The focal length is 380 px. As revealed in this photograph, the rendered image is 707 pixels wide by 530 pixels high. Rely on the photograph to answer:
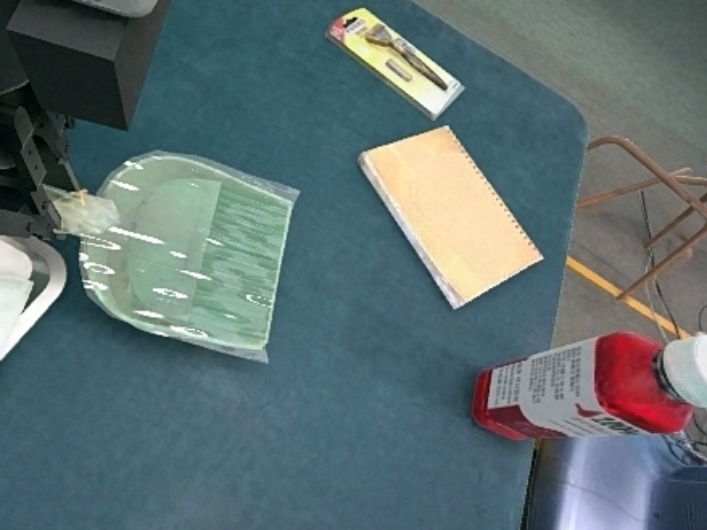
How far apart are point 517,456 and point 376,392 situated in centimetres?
15.8

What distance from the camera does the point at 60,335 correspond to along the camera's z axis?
0.267 metres

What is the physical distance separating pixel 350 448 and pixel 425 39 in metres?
0.599

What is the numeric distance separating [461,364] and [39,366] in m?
0.379

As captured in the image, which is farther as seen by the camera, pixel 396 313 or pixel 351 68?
pixel 351 68

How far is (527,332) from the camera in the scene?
45.2cm

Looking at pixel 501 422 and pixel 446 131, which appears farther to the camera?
pixel 446 131

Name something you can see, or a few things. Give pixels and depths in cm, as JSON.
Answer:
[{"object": "tan notebook", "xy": [461, 197], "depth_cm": 49.0}, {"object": "red bottle", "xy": [598, 401], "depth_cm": 26.9}, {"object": "green dustpan", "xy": [181, 255], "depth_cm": 25.8}, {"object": "packaged razor", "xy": [392, 47], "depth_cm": 58.0}]

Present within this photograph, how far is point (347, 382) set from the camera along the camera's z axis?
1.123 ft

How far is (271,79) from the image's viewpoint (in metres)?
0.479

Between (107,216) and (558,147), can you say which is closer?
(107,216)

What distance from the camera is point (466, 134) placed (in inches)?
22.47

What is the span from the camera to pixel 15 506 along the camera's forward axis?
21.0 cm

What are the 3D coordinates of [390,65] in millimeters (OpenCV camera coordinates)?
(43, -263, 559)

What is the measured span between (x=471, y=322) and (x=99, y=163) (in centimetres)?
41.1

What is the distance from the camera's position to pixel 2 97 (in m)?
0.153

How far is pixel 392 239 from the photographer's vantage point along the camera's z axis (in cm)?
43.9

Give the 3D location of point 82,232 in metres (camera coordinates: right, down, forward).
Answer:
(-0.176, -0.020, 0.227)
